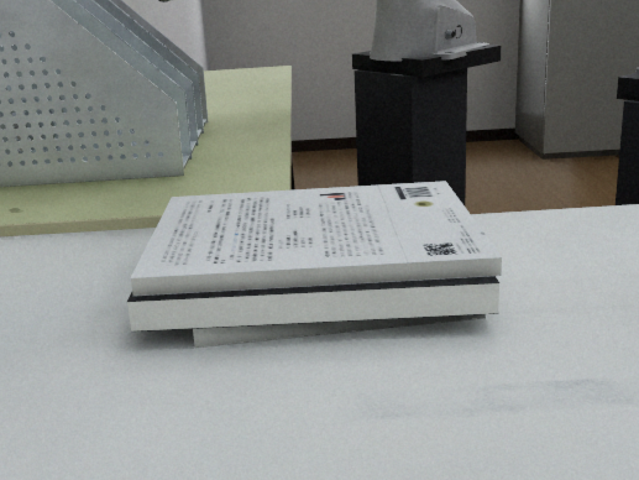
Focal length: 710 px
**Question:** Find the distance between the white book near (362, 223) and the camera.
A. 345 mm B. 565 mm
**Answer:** B. 565 mm

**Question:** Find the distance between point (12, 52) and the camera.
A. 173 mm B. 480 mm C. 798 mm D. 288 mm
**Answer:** C. 798 mm

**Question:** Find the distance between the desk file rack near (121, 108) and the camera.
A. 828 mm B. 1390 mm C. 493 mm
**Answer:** A. 828 mm

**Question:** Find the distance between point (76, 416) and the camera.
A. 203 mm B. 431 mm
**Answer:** B. 431 mm

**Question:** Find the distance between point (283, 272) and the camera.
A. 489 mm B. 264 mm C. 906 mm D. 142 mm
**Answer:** A. 489 mm

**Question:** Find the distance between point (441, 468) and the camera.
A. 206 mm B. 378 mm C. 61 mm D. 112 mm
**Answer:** B. 378 mm

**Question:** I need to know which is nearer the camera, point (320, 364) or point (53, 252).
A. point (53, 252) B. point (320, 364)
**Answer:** B. point (320, 364)

